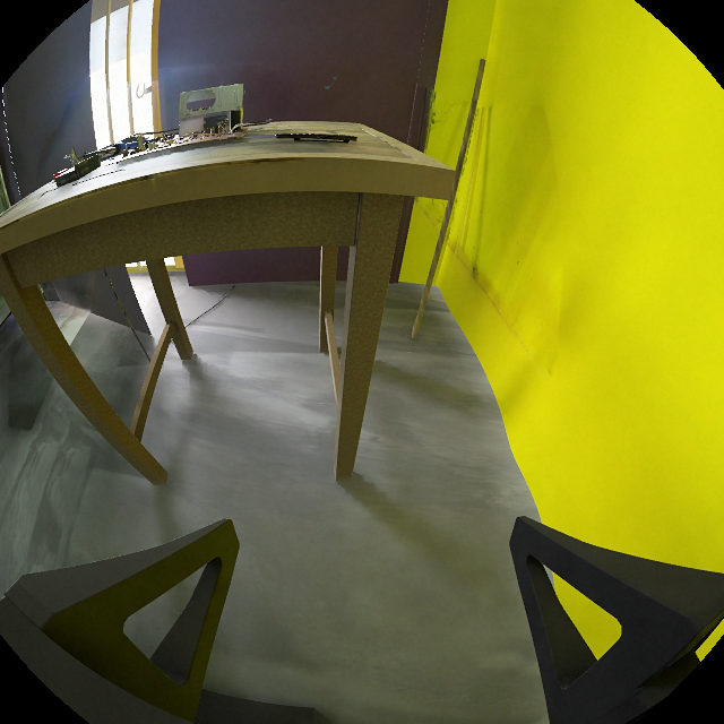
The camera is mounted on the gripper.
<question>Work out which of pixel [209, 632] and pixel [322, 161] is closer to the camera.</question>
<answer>Pixel [209, 632]</answer>
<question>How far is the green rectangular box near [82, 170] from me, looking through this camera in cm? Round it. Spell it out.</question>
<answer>Twenty-four centimetres</answer>
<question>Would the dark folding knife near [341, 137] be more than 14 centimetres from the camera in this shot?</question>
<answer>Yep</answer>
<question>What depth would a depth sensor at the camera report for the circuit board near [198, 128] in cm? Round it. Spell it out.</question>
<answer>Forty-one centimetres</answer>
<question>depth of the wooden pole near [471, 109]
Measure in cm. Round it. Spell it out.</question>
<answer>Eighty-four centimetres</answer>
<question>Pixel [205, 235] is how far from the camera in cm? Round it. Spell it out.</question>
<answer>Twenty-nine centimetres</answer>
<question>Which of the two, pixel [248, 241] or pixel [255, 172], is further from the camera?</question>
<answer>Pixel [248, 241]</answer>
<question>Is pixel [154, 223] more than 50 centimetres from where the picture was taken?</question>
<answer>Nope</answer>
